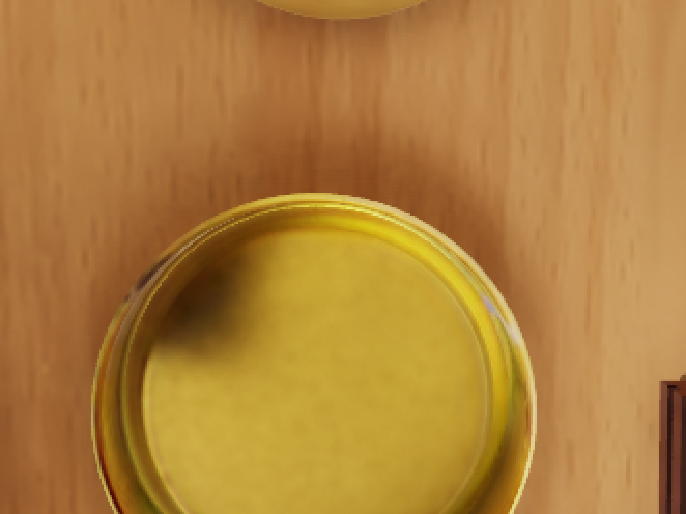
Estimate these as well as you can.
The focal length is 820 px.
Query: What's the distance from my viewpoint to the gold lid @ x=291, y=463?
Result: approx. 13.3 centimetres
Query: More than 30 centimetres between the camera and the surface at x=467, y=334? Write 1 for yes and 0 for no.
Result: 0
Query: What's the length of the vector from the surface at x=336, y=496 to the gold lid @ x=291, y=463?
Result: approx. 0.9 centimetres
Query: Distance of the surface at x=115, y=359 from camera < 20 centimetres? Write 1 for yes and 0 for no.
Result: 1
Query: From this vantage point, how far off is the surface at x=258, y=303?
Result: approx. 13.0 centimetres
Query: camera to the surface at x=197, y=419 distance pls
Result: approx. 13.2 centimetres
Query: Measure the straight-line distance from the surface at x=467, y=334 to the surface at x=197, y=419.
Result: approx. 4.4 centimetres
